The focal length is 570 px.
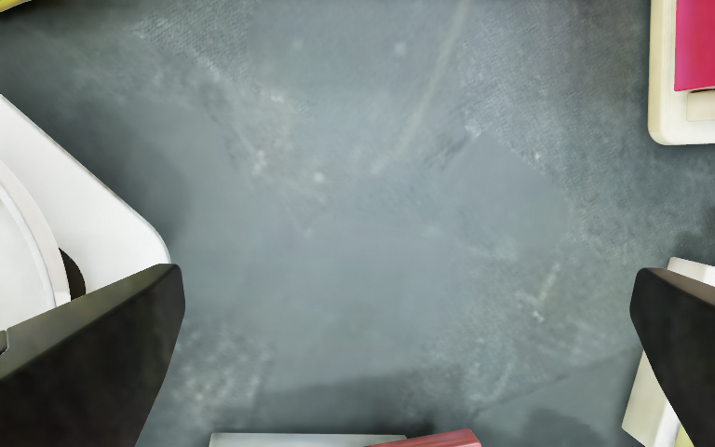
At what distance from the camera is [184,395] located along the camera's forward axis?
0.200m

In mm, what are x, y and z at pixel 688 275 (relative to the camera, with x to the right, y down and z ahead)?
(121, 19, 211)

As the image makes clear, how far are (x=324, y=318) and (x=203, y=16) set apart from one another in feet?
0.360

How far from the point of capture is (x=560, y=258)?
0.707 feet

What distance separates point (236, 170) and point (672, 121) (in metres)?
0.155

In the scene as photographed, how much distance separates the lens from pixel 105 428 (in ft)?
0.272

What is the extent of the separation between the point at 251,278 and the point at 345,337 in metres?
0.040

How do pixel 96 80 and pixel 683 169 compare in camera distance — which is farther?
pixel 683 169

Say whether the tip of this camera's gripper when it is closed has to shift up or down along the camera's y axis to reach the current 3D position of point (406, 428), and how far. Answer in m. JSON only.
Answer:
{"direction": "down", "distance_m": 0.063}

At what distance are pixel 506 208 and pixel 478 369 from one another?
0.201ft

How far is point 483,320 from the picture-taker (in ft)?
0.701

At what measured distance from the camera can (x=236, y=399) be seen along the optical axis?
0.203m

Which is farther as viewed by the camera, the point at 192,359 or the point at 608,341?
the point at 608,341

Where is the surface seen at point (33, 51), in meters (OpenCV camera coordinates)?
(-0.101, -0.054, 0.180)

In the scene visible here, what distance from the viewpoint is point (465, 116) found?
20.3cm

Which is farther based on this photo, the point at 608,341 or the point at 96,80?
the point at 608,341

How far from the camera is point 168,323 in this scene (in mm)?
102

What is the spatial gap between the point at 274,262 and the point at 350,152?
1.83 inches

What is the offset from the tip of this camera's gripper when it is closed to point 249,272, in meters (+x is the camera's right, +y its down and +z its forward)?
(-0.047, 0.004, 0.087)

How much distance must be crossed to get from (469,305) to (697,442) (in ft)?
0.402

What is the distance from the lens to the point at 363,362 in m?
0.209

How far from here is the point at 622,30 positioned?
0.208 m

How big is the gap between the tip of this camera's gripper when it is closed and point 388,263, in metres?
0.095

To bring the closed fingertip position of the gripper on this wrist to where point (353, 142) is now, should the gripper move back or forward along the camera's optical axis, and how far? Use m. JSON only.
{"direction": "forward", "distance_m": 0.088}

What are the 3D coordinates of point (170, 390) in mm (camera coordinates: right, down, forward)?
(-65, 58, 199)
